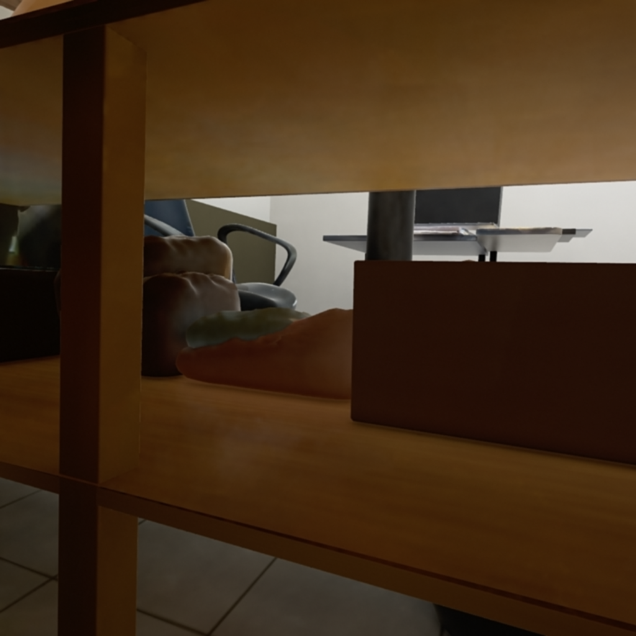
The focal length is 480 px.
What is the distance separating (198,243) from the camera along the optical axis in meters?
1.074

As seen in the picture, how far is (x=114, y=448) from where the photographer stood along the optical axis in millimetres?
435

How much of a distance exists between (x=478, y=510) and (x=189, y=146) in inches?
25.20

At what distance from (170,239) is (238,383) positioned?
0.394 meters

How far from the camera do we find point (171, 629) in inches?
30.78

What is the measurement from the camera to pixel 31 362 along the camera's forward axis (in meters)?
1.001

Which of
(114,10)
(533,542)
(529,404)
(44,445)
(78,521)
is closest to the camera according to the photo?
(533,542)

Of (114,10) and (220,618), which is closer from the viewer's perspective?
(114,10)

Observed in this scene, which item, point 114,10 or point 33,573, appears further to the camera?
point 33,573

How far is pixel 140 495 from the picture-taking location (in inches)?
15.83

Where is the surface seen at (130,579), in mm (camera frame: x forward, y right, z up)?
(464, -182, -253)

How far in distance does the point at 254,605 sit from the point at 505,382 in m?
0.614

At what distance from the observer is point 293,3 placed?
35.6 cm

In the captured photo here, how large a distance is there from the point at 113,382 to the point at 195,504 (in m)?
0.131

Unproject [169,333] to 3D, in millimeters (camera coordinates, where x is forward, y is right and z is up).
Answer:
(882, -273, -29)

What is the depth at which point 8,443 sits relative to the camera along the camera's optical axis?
51.2 cm

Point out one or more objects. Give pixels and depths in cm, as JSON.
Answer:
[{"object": "dark brown box", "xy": [441, 330], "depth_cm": 58.6}]

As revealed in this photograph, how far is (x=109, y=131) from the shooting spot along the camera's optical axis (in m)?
0.407
